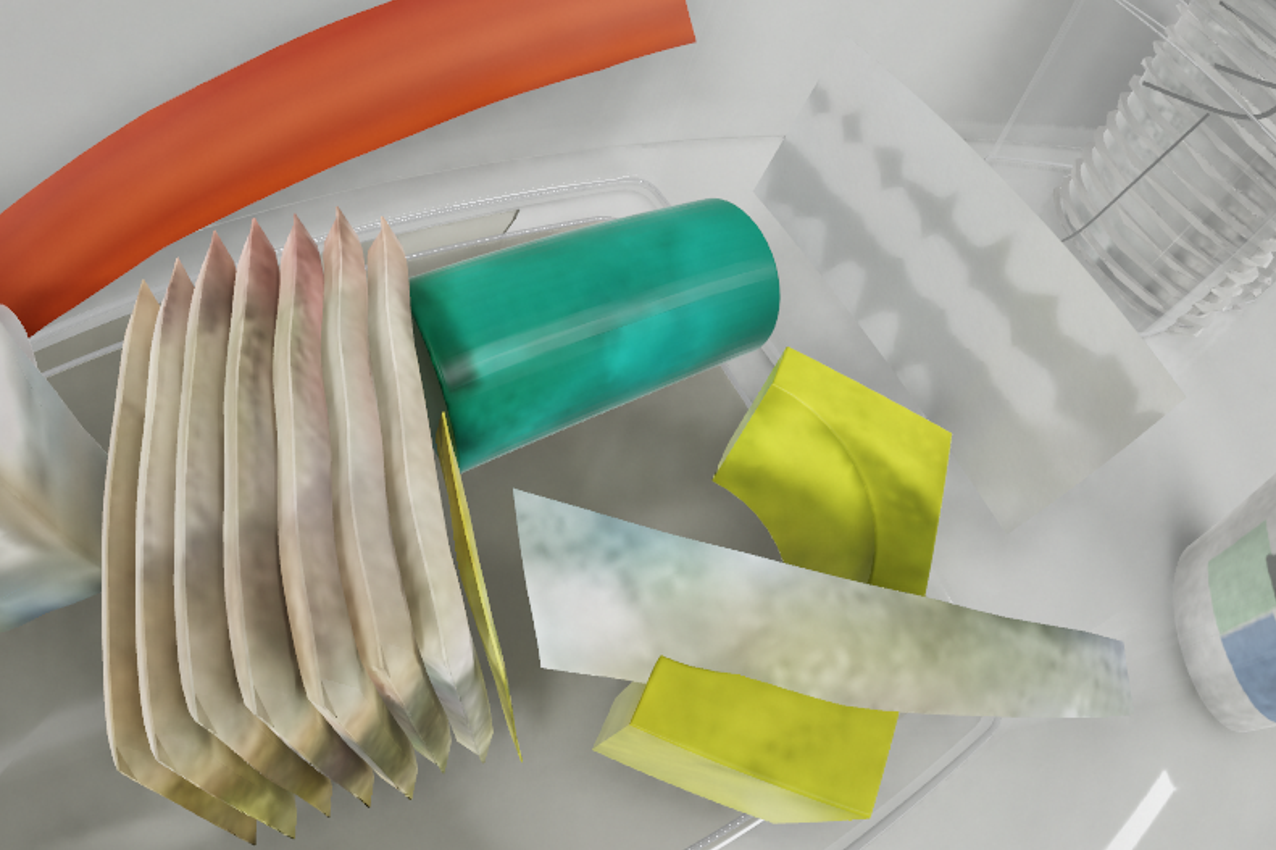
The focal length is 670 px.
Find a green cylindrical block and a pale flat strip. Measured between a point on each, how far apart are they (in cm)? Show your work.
Green cylindrical block: pixel (586, 299), depth ~ 9.1 cm
Pale flat strip: pixel (594, 625), depth ~ 6.8 cm
Difference in the image plane ~ 4.0 cm
Depth difference = 9.1 - 6.8 = 2.3 cm
Distance = sqrt(difference in the image plane**2 + depth difference**2) = sqrt(4.0**2 + 2.3**2) = 4.6 cm
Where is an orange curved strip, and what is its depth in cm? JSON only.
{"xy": [260, 137], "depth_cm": 9.1}
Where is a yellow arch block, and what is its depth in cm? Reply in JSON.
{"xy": [838, 476], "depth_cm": 9.2}
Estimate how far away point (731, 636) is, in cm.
7.0
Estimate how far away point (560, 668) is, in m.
0.065
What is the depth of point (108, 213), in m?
0.083
